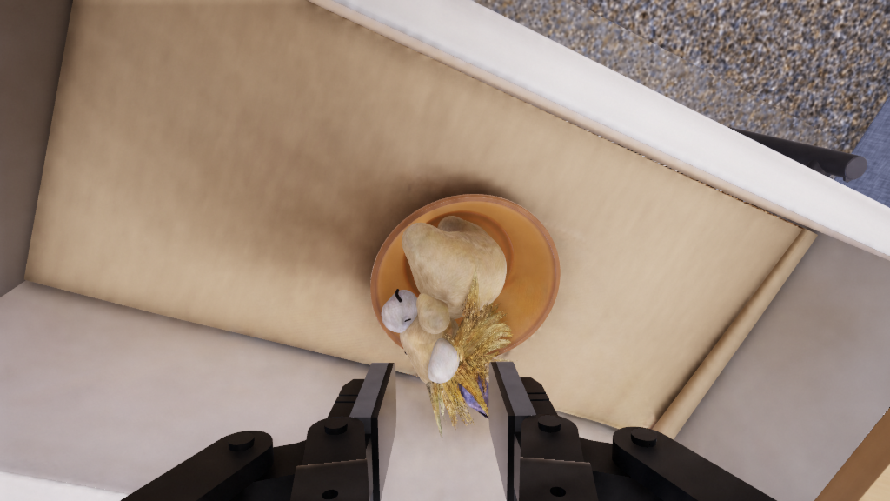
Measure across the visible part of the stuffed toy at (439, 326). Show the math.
Physical size ≈ 4.4 cm
Edges: (392, 331), (497, 321)
Size in the image = √((497 − 392)² + (331 − 321)²) = 105 px
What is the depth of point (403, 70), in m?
0.201
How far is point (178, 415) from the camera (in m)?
0.180
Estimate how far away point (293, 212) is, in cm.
21.7
